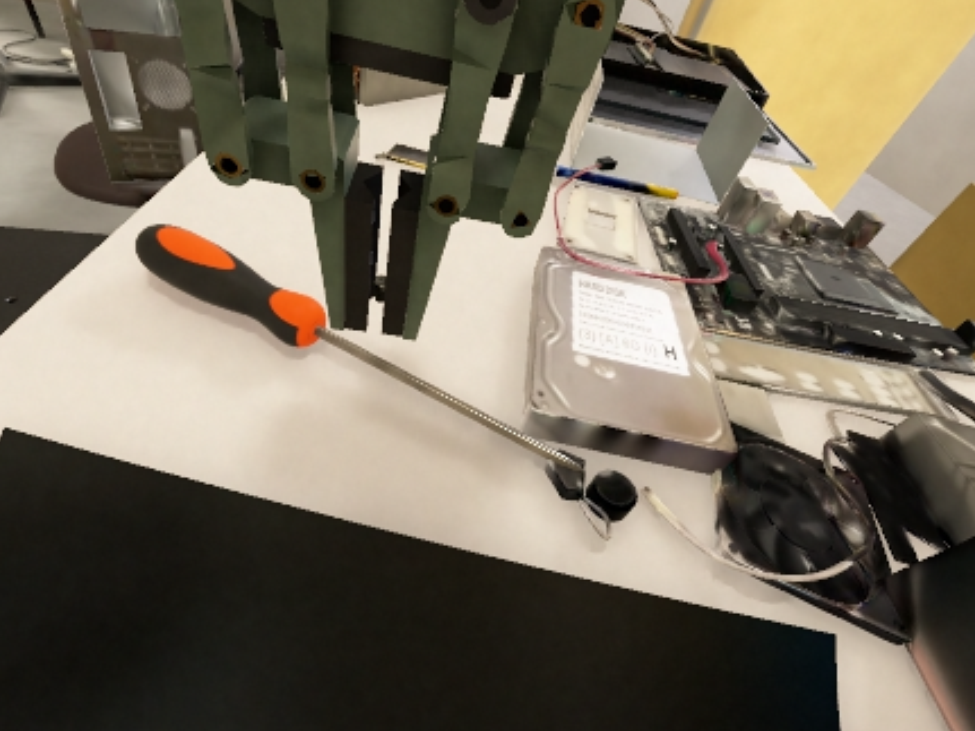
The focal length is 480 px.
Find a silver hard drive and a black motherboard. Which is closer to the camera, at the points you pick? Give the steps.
Silver hard drive: pixel (654, 397), depth ≈ 24.3 cm
Black motherboard: pixel (824, 299), depth ≈ 37.1 cm
Depths: 24.3 < 37.1
Answer: silver hard drive
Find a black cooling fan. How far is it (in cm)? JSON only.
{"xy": [820, 557], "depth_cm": 21.5}
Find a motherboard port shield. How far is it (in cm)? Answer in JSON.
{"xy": [736, 365], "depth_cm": 30.1}
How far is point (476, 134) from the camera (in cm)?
10.8
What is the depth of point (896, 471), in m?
0.262
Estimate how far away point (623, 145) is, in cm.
53.2
